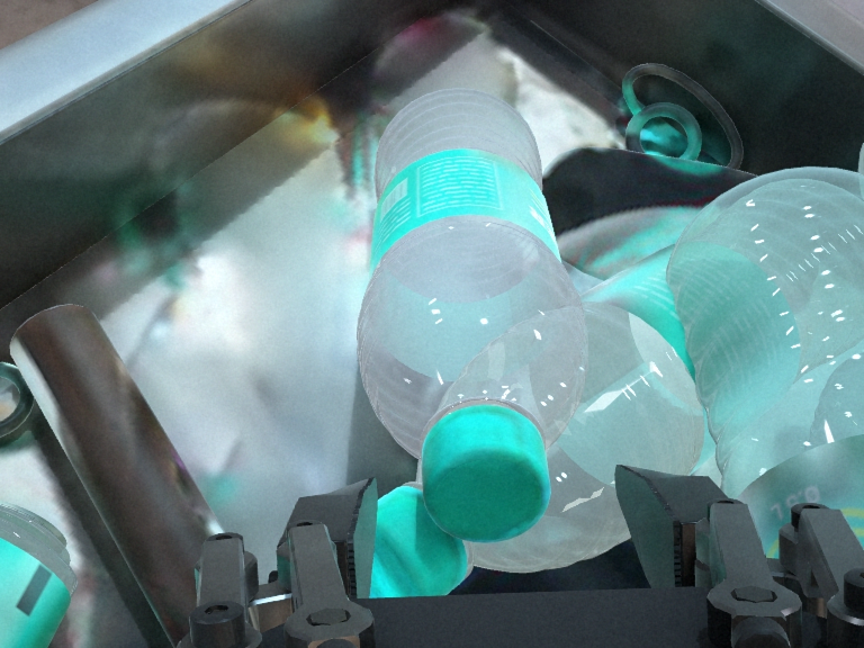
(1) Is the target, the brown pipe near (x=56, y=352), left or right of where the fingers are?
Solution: Left.
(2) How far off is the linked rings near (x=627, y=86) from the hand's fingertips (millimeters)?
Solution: 301 millimeters.
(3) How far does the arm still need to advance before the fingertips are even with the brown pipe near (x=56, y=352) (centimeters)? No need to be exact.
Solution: 9 centimeters.
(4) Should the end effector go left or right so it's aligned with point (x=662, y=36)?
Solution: Right.
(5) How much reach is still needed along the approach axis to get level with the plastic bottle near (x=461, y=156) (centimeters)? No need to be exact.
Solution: 12 centimeters.
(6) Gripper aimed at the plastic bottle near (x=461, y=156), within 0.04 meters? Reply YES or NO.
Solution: NO.
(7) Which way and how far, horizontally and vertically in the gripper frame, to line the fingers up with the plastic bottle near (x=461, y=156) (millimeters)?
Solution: Left: 5 millimeters; up: 78 millimeters.
